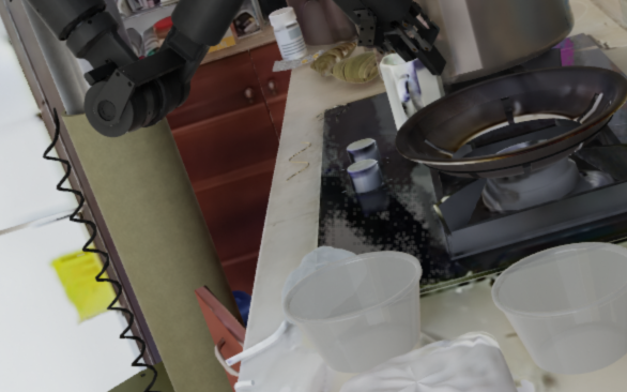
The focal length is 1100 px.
Question: What margin of depth does the pan support at column 464, row 229 have over the clear tub at column 364, row 308?
Answer: Around 0.17m

Question: how far between pixel column 122, row 190 and the clear tub at column 364, row 308
Answer: Around 0.87m

Question: Do you think the white pill bottle at column 289, row 51 or pixel column 233, row 39 is closer to the camera?
Answer: The white pill bottle at column 289, row 51

Question: depth from camera for pixel column 229, row 44
Answer: Around 2.67m

Question: How much distance separates the camera from pixel column 304, row 56?
Answer: Around 2.30m

Question: How far away from the viewer does pixel column 577, row 36 sit?
Answer: Around 1.78m

Question: How far off is pixel column 92, row 121 from whoever took this picture?
Answer: Around 1.25m

